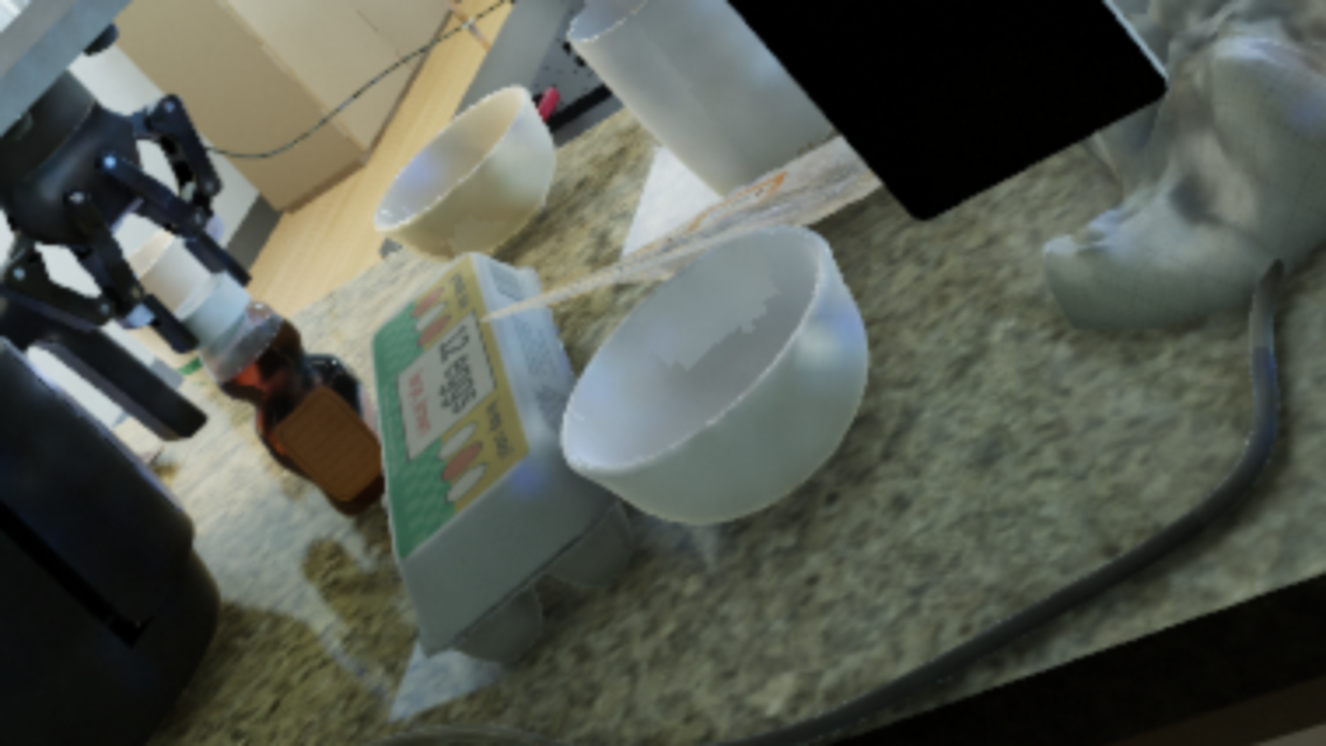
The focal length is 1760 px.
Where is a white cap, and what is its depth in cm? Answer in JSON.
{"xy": [208, 309], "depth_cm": 91.2}
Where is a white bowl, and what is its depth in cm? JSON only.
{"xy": [656, 408], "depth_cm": 73.5}
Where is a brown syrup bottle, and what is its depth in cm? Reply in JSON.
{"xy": [257, 365], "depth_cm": 91.8}
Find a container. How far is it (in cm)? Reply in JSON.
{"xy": [449, 380], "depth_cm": 82.3}
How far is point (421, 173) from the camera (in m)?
1.180
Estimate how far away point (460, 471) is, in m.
0.737
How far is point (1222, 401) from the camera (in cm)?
54.6
